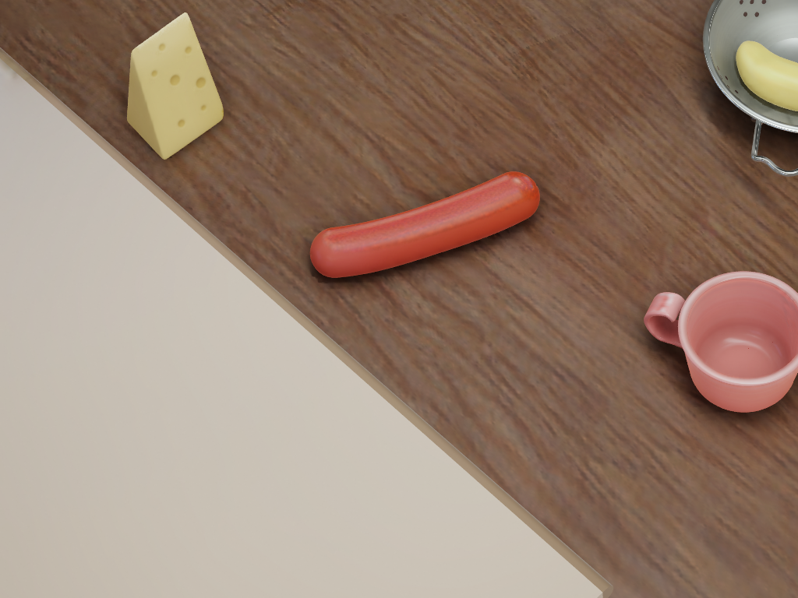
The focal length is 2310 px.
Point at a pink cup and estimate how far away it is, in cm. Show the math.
Location: (733, 318)
Opposite edges: (720, 275), (720, 407)
Span in pixels = 407 - 275 = 132 px
True span ≈ 6.1 cm
Depth = focal length · true span / span in pixels = 2310 · 6.1 / 132 = 106.8 cm
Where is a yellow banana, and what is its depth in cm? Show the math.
Location: (769, 75)
Opposite edges: (759, 96), (779, 56)
Span in pixels = √((779 - 759)² + (96 - 56)²) = 45 px
True span ≈ 2.2 cm
Depth = focal length · true span / span in pixels = 2310 · 2.2 / 45 = 112.9 cm
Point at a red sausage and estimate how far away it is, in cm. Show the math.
Location: (394, 247)
Opposite edges: (312, 263), (539, 192)
Span in pixels = √((539 - 312)² + (263 - 192)²) = 238 px
True span ≈ 11.6 cm
Depth = focal length · true span / span in pixels = 2310 · 11.6 / 238 = 112.6 cm
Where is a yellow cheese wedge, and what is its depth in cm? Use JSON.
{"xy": [179, 86], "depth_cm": 116.4}
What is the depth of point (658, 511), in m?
1.054
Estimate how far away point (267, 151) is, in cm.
117.7
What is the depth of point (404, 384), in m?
1.100
